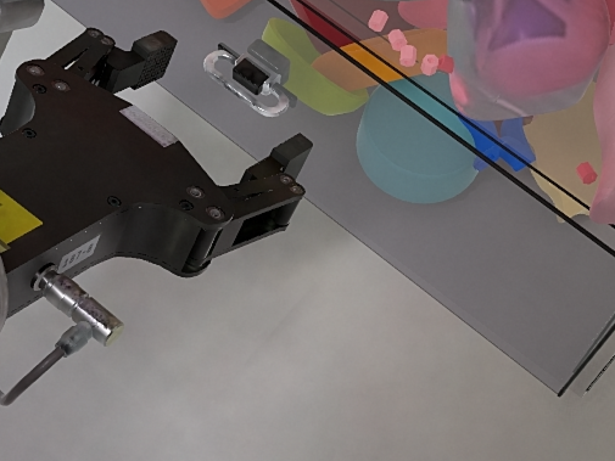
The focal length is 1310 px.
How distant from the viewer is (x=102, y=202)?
407mm

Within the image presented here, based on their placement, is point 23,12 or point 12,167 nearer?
point 23,12

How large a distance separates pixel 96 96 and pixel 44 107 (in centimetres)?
2.2

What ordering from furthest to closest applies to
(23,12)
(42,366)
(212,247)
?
(212,247)
(42,366)
(23,12)

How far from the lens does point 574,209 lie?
20.86 inches

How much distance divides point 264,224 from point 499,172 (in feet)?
0.285

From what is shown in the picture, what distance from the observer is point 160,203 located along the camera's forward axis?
0.417m

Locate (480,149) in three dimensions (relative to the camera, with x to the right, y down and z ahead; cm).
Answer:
(6.9, -3.3, 52.4)

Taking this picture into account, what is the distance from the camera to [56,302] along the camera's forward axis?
386 mm

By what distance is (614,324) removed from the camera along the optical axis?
17.51 inches

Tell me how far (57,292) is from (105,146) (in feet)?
0.205

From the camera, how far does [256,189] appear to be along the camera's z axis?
448 mm

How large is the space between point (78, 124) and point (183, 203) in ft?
0.145

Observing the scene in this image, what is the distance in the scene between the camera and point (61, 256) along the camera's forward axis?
394 mm

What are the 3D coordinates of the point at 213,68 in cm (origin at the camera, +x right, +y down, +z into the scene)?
(-3.5, -6.0, 49.1)

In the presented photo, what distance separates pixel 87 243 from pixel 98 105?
0.195ft

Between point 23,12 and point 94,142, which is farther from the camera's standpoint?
point 94,142

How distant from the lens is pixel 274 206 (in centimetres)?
44.7

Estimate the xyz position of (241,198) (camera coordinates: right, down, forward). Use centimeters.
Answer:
(-2.2, -1.1, 44.3)

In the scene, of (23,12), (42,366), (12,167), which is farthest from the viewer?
(12,167)

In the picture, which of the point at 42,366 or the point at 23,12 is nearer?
the point at 23,12

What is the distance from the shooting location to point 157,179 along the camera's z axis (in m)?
0.426

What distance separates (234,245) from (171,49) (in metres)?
0.092
